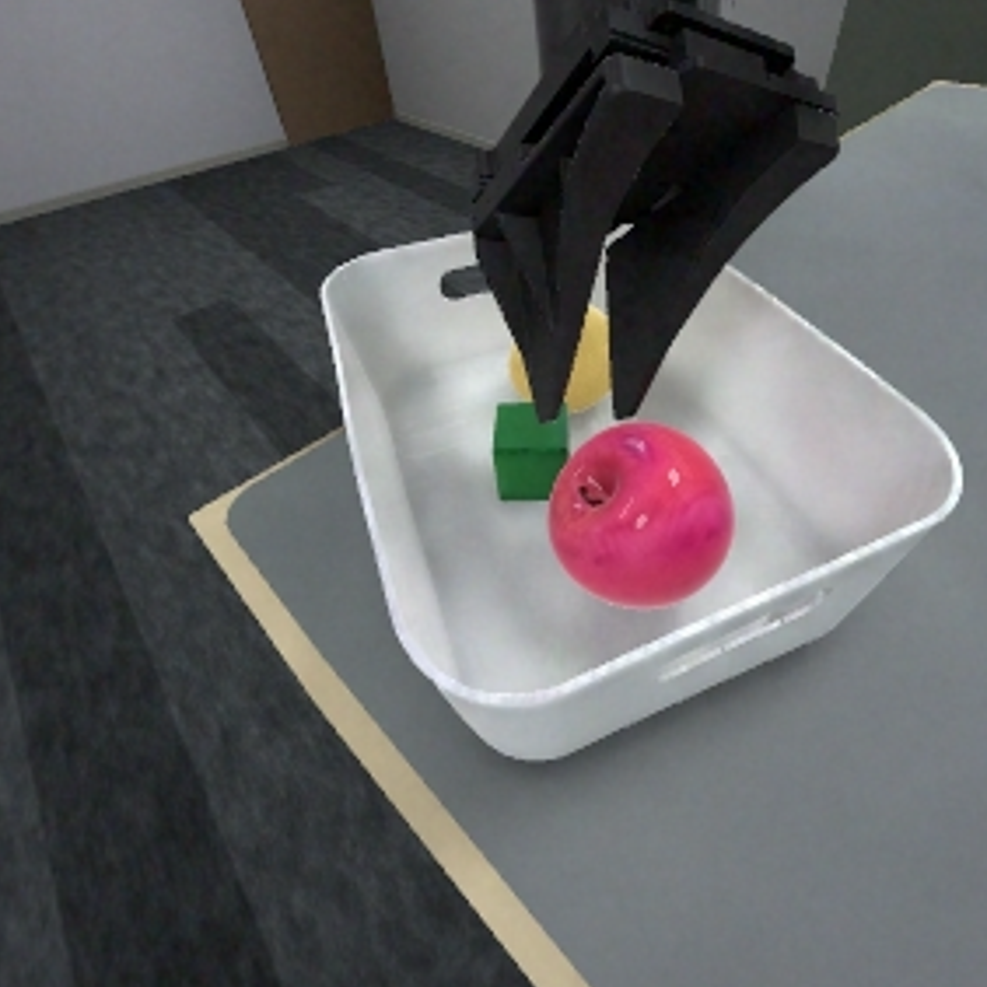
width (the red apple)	7.8 cm
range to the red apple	22.3 cm
